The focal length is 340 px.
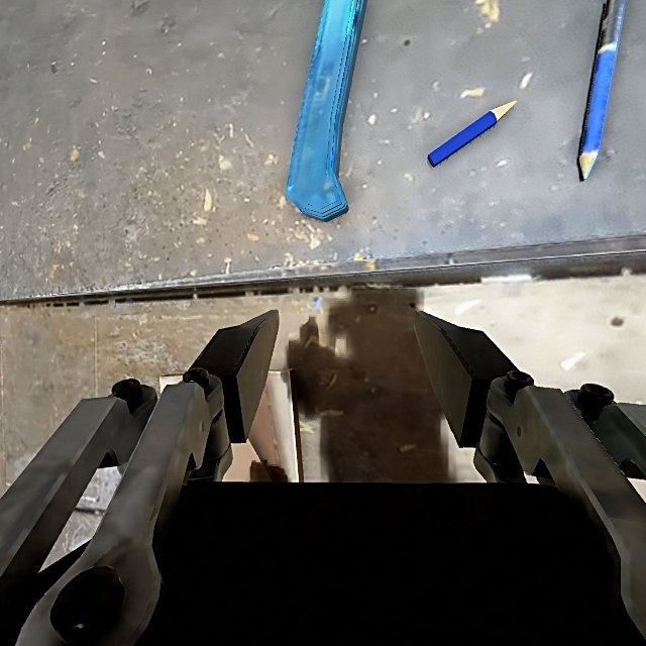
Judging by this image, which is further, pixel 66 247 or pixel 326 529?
pixel 66 247

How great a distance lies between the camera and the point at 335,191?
201 mm

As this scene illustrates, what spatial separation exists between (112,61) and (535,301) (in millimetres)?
339

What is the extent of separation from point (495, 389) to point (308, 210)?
165mm

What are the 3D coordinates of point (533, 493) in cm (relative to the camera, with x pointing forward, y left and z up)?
(4.7, -2.9, -2.3)

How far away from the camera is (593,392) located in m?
0.065

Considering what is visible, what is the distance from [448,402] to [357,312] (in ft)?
0.449

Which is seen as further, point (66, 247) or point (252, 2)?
point (66, 247)

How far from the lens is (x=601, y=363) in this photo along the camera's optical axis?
19.4 cm

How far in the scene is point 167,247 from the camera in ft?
0.807

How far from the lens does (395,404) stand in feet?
0.730

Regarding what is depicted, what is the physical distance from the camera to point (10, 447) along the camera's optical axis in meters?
0.307

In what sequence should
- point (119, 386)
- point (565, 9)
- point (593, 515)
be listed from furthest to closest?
point (565, 9) > point (119, 386) > point (593, 515)

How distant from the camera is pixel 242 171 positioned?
0.230 m

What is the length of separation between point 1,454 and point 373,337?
1.168ft

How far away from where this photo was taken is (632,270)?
18.9 cm

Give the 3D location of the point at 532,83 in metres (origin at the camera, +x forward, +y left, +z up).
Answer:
(0.186, -0.115, 0.132)

